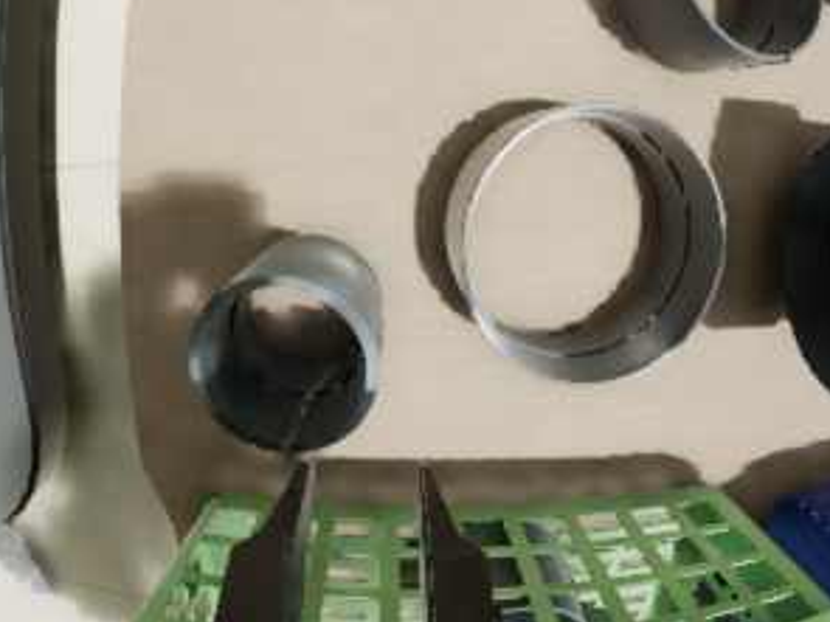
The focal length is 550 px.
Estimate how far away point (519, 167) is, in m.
0.22
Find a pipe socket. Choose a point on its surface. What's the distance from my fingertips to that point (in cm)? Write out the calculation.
Where the fingertips would meet: pixel (365, 468), depth ≈ 13.3 cm
Pipe socket: pixel (291, 417), depth ≈ 18.6 cm
Forward = object depth - fingertip depth = 18.6 - 13.3 = 5.3 cm
Right of the fingertips ≈ -2.8 cm
Down from the fingertips ≈ 0.2 cm
Total distance = √(forward² + right² + down²) = √(5.3² + (-2.8)² + 0.2²) = 6.0 cm
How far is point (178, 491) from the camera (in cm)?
26.0
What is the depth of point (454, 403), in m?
0.25
